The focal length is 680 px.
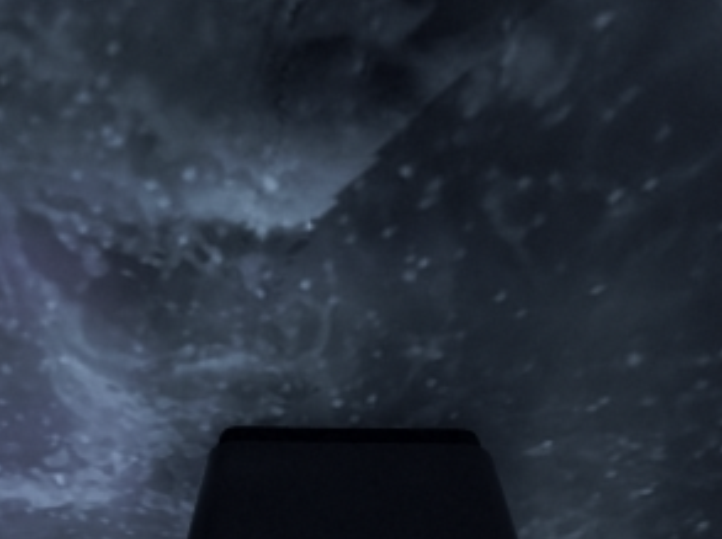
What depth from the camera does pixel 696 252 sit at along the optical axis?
0.108 m

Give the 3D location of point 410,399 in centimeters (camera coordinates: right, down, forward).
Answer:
(0.8, 2.2, 11.8)

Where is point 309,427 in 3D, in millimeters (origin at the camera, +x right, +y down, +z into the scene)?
(-9, 27, 120)

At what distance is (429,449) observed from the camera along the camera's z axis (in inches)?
4.44

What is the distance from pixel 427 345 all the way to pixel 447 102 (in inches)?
1.57

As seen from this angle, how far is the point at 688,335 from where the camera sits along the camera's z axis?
0.375 ft

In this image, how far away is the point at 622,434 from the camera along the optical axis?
123 millimetres

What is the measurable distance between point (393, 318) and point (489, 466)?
27mm

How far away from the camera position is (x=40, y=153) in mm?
96

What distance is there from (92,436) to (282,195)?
0.057 meters

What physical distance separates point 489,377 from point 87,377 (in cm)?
6.7

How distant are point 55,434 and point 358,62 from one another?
0.082m

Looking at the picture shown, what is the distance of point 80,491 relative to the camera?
0.408ft

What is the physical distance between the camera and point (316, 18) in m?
0.089

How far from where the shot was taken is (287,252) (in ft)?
0.343

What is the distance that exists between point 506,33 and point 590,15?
11mm

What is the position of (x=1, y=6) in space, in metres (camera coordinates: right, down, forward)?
(-0.048, -0.036, 0.087)

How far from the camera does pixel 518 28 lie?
0.091m
